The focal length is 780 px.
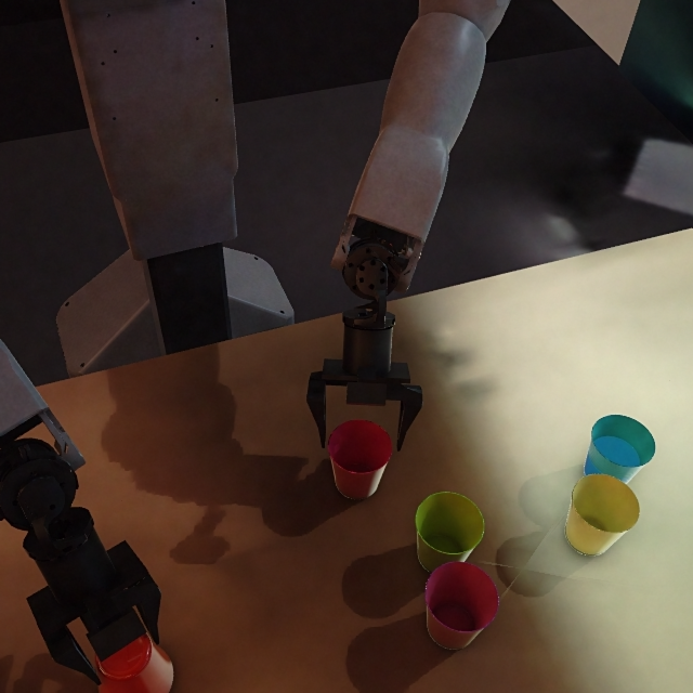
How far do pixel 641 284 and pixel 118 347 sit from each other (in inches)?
38.83

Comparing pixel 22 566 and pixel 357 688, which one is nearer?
pixel 357 688

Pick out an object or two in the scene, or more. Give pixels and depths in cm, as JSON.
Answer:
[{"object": "blue cup", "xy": [623, 445], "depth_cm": 99.2}, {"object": "crimson cup", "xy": [360, 480], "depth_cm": 92.2}, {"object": "magenta cup", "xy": [457, 607], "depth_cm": 88.6}, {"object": "green cup", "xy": [446, 518], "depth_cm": 92.2}, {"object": "yellow cup", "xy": [591, 520], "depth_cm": 96.6}]

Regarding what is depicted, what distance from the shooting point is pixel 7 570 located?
0.897 m

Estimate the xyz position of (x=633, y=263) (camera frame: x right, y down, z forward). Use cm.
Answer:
(47.2, -13.6, 128.5)

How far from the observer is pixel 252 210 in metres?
2.482

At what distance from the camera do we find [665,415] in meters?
1.082

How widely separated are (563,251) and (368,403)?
1.745m

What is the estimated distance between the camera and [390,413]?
1065mm

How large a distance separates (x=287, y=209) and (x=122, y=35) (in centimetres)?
156.1

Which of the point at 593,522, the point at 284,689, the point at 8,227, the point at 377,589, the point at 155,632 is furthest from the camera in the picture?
the point at 8,227

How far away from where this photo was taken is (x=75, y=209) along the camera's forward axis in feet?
8.042

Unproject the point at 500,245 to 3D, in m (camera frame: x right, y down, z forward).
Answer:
(0.478, -0.313, 2.421)

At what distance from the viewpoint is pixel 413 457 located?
3.346 ft

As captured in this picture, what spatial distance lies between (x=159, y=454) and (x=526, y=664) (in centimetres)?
50.8

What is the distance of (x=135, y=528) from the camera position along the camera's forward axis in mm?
937

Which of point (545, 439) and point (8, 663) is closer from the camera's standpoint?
point (8, 663)

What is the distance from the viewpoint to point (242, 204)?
2.501 m
